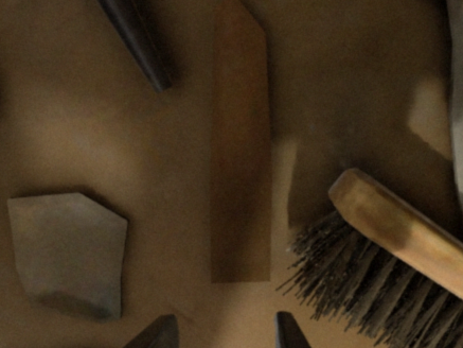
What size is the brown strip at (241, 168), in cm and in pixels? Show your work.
True size ≈ 9.7 cm
Edges: (241, 3), (241, 282)
Size in the image = 282 - 3 = 279 px
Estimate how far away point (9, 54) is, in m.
0.092
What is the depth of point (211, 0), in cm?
8.6
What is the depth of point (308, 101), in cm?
9.8
